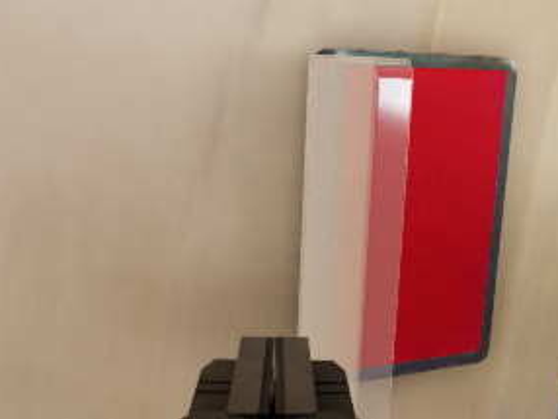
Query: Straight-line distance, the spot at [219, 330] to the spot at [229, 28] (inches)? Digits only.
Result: 4
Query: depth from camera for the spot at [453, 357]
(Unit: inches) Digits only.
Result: 12
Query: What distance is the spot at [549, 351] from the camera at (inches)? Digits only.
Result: 13
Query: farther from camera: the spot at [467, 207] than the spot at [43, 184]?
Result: yes
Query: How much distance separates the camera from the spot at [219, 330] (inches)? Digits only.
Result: 11
